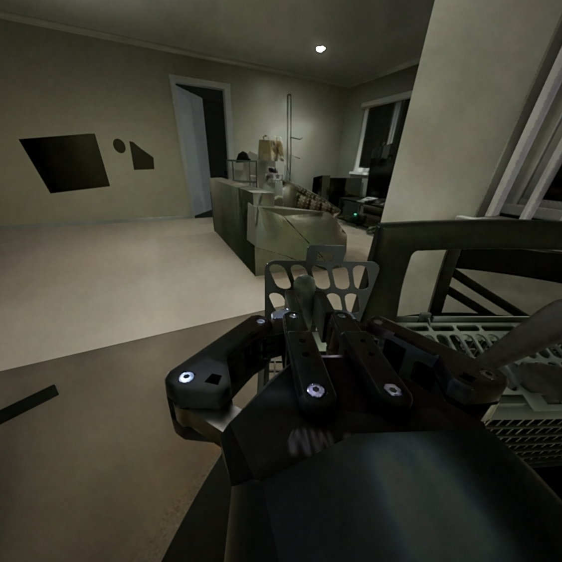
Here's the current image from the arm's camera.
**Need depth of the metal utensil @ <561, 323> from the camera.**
11.7 centimeters

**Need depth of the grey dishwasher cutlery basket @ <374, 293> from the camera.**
20.8 centimeters

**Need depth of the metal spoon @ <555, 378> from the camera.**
15.9 centimeters

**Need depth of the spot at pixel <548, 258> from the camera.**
52.4 centimeters

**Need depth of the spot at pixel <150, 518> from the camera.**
68.4 centimeters

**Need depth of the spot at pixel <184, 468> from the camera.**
81.5 centimeters

